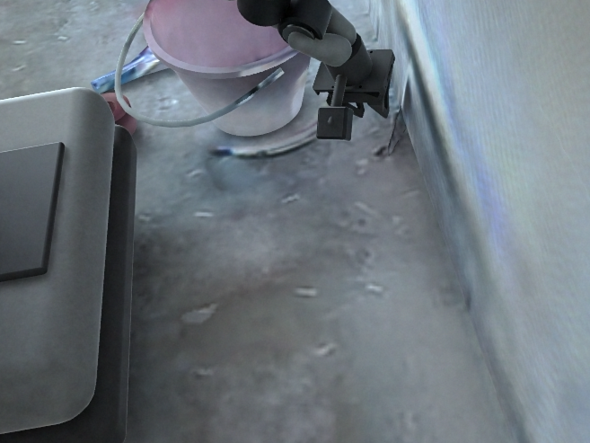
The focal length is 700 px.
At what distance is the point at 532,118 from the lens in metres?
0.52

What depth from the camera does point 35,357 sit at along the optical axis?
25.67 inches

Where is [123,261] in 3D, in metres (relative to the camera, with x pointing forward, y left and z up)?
(0.850, 0.208, -0.049)

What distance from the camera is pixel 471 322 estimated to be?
2.783ft

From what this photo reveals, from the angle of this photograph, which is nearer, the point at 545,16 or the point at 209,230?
the point at 545,16

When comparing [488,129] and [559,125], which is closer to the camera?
[559,125]

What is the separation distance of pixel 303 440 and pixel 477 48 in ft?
1.50

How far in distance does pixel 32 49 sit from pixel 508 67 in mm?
1081

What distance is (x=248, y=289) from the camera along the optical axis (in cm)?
92.6

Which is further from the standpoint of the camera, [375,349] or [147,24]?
[147,24]

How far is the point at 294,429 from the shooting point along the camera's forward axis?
78.8 centimetres

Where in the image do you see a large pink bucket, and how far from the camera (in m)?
[204, 52], 1.149 m

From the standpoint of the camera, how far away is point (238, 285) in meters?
0.93

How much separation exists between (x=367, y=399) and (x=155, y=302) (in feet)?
1.03

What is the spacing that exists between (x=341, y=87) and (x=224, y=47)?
0.35m

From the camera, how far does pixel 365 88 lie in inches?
35.68

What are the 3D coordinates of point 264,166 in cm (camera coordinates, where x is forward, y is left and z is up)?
(107.6, 4.7, 8.4)

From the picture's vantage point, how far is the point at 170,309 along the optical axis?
921 mm
